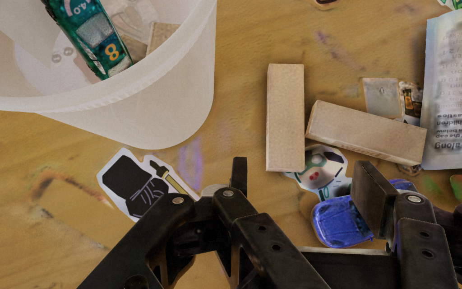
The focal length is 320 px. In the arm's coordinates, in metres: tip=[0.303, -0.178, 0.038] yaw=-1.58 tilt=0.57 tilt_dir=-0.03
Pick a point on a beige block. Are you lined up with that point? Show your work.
Beige block: pixel (284, 100)
Spot straight below the gripper: (282, 182)
Offset right in the image ≈ -0.002 m
Offset up in the image ≈ 0.055 m
Image right, in the arm's axes = (cos(yaw), sin(yaw)) = (cos(-1.58), sin(-1.58)) = (-0.009, -1.000)
Image up, in the arm's axes = (-sin(yaw), cos(yaw)) = (1.000, -0.009)
Move = offset right × image right + offset up × image up = -0.002 × (-0.009, -1.000) + 0.055 × (1.000, -0.009) = (0.055, 0.002) m
New position = tip + move = (0.303, -0.178) + (0.055, 0.002) = (0.358, -0.176) m
Length of the move = √(0.055² + 0.002²) = 0.055 m
Lined up (within 0.02 m)? 0.055 ≥ 0.02, so no
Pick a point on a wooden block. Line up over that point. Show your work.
Wooden block: pixel (332, 129)
Spot straight below the gripper: (282, 182)
Offset right in the image ≈ 0.031 m
Offset up in the image ≈ 0.035 m
Image right, in the arm's axes = (cos(yaw), sin(yaw)) = (cos(-1.58), sin(-1.58)) = (-0.009, -1.000)
Image up, in the arm's axes = (-sin(yaw), cos(yaw)) = (1.000, -0.009)
Move = offset right × image right + offset up × image up = 0.031 × (-0.009, -1.000) + 0.035 × (1.000, -0.009) = (0.035, -0.031) m
New position = tip + move = (0.303, -0.178) + (0.035, -0.031) = (0.338, -0.209) m
Length of the move = √(0.035² + (-0.031)²) = 0.047 m
Lined up before the move (within 0.02 m)? 0.047 ≥ 0.02, so no
